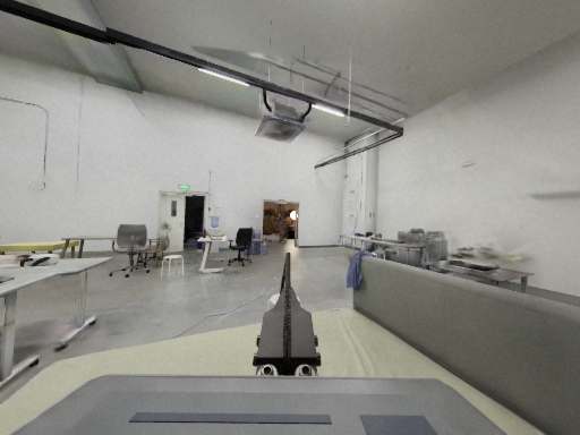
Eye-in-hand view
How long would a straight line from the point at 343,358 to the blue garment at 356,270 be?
700 millimetres
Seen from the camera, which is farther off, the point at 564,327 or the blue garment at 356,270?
the blue garment at 356,270
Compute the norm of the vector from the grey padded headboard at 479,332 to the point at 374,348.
549 millimetres
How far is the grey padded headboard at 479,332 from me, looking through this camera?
869 millimetres
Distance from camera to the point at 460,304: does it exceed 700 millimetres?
yes
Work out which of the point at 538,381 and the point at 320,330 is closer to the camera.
the point at 538,381
